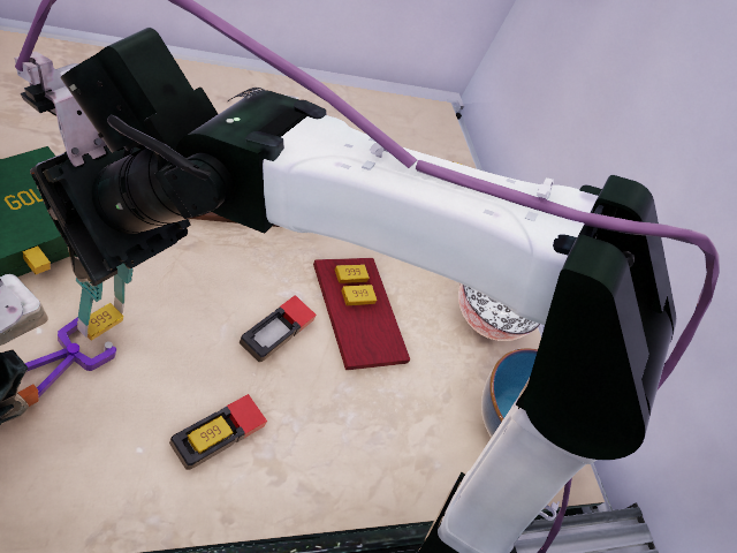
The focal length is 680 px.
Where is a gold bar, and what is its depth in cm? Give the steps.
Position in the image: (206, 434)
Opposite edges: (191, 445), (227, 424)
Apparent span = sqrt((227 - 191)^2 + (445 - 424)^2) = 42 px
Real span ≈ 4.1 cm
Distance = focal length * real span / apparent span = 680 * 4.1 / 42 = 66.4 cm
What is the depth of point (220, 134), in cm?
39.5
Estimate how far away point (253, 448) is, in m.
0.699
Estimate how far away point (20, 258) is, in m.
0.703
